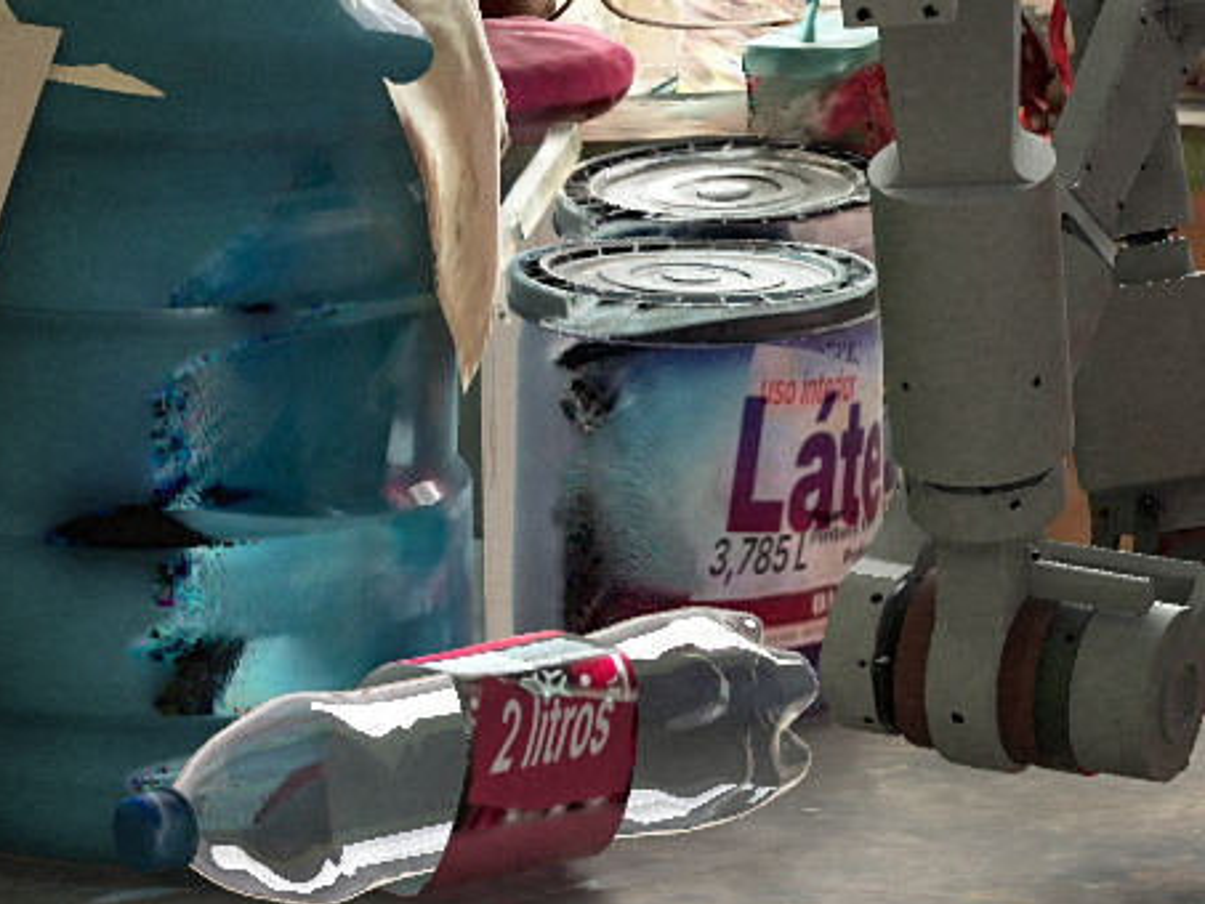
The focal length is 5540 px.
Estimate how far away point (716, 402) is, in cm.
246.8
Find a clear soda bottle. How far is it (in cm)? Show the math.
Position in the image: (405, 772)
Endpoints: (476, 646), (523, 871)
Span in the image = √((523 − 476)² + (871 − 646)²) = 230 px
Physical span ≈ 9.3 cm
Depth = focal length × physical span ÷ span in the image = 5540 × 9.3 ÷ 230 = 224.0 cm
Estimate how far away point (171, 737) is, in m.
2.252
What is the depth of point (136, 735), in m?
2.252
